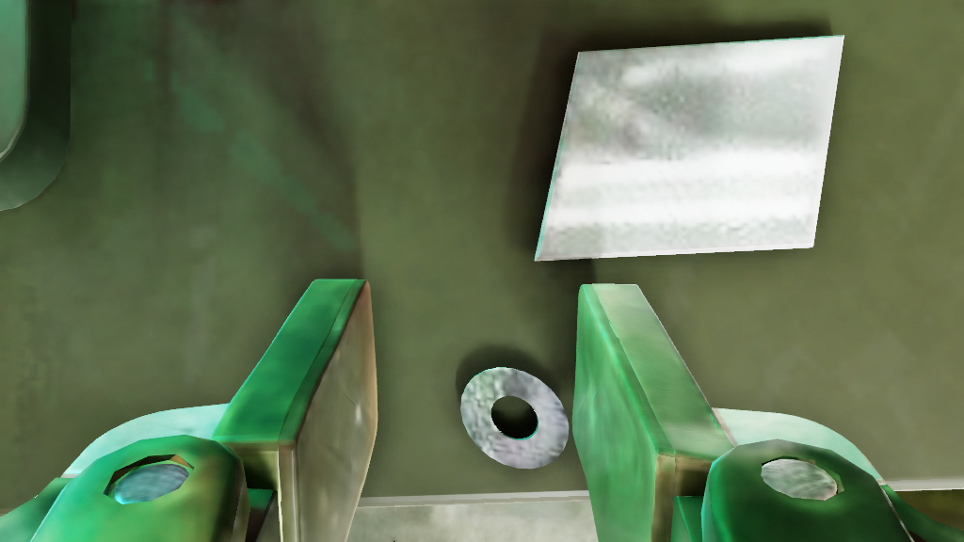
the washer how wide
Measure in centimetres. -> 1.5 centimeters
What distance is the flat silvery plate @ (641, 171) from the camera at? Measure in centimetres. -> 10.0 centimeters
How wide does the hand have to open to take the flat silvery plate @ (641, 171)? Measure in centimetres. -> 3.7 centimeters
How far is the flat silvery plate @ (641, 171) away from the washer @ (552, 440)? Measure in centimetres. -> 3.9 centimeters
